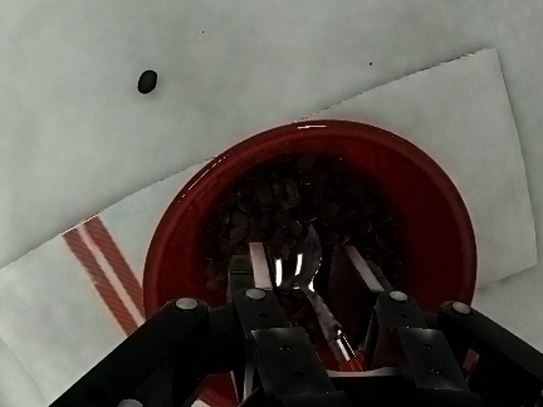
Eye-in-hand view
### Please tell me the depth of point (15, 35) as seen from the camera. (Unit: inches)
8.5 inches

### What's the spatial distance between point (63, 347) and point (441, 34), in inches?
11.2 inches

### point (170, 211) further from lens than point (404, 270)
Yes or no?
no

